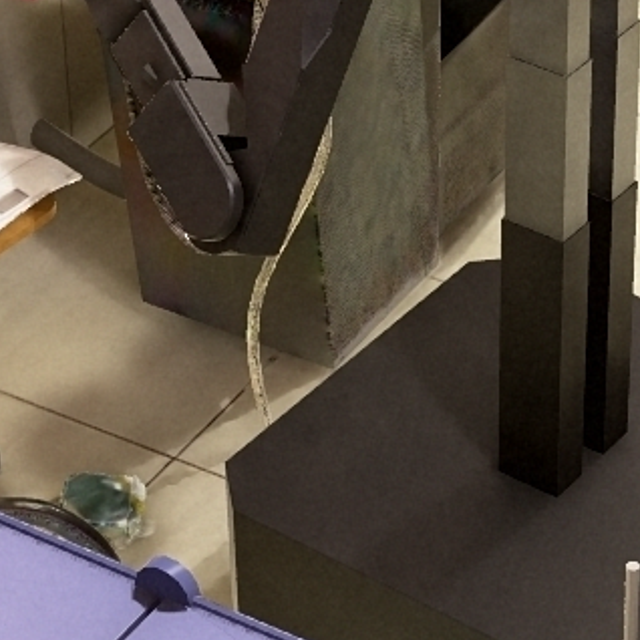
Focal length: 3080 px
The estimated distance from the surface at (622, 514) to the surface at (453, 373) is 0.3 m.
Taking depth into account, the surface at (524, 99) and the surface at (588, 425) are 0.5 m apart.
Measured from the camera, the surface at (453, 373) is 3.7 m away.
In camera coordinates, the surface at (622, 514) has a depth of 3.4 m.
The surface at (588, 425) appears at a camera distance of 3.5 m.
The scene depth at the surface at (502, 618) is 3.3 m.
Seen from the camera, the surface at (538, 218) lies at a depth of 3.3 m.
From the surface at (502, 618) to the surface at (538, 218) it is 0.4 m.
